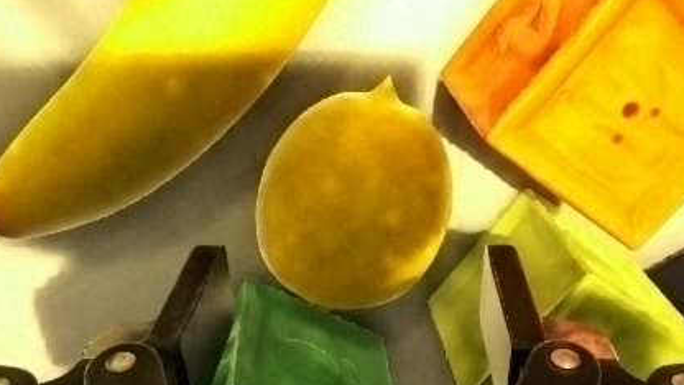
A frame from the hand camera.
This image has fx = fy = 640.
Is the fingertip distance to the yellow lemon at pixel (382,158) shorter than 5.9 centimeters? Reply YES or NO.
YES

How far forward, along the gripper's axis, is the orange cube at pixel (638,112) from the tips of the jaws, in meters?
0.008 meters

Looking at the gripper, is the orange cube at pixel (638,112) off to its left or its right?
right

